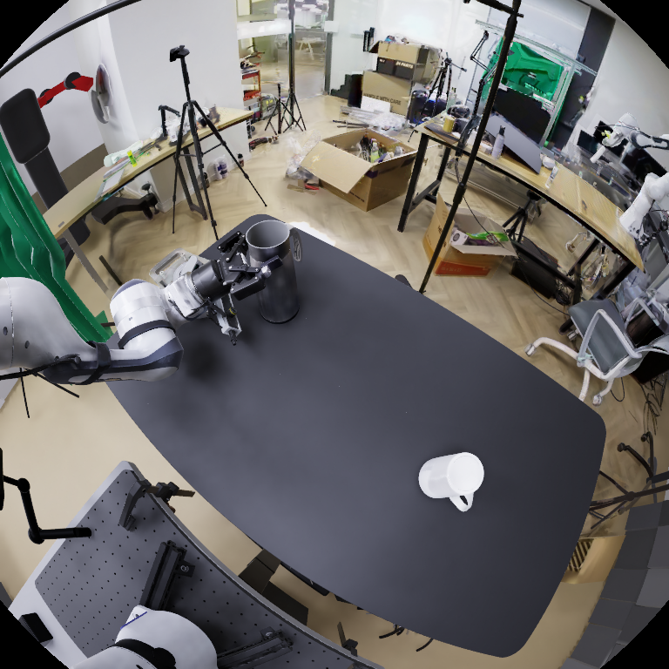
The straight-line distance between the silver metal pitcher seen at x=270, y=299 and the white mug seen at x=456, y=475 is 48.3 cm.
The difference in camera distance, the silver metal pitcher seen at x=270, y=299 minus the white mug seen at x=456, y=475, is 19.0 cm.
Of the surface at x=24, y=286 and the surface at x=561, y=445, the more distant from the viewpoint is the surface at x=561, y=445.
The surface at x=444, y=309 appears at a camera distance of 72.5 cm.
Seen from the camera, the surface at x=251, y=297 lies further off than the surface at x=233, y=327 by about 14.9 cm.
